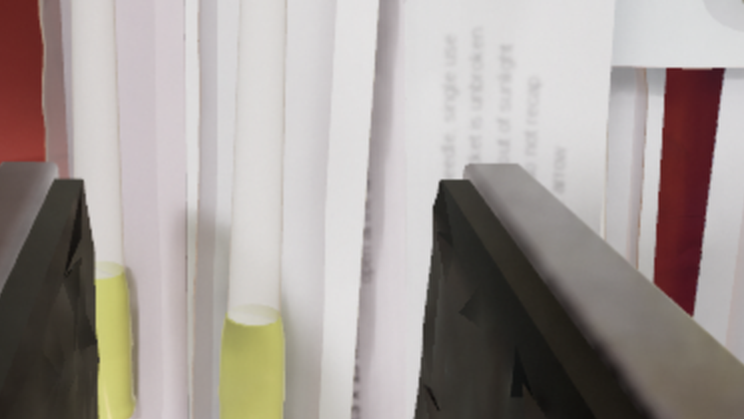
How far would my fingertips travel in a straight line to get to the surface at (x=354, y=112) (inches)? Return JSON. -> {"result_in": 1.0}
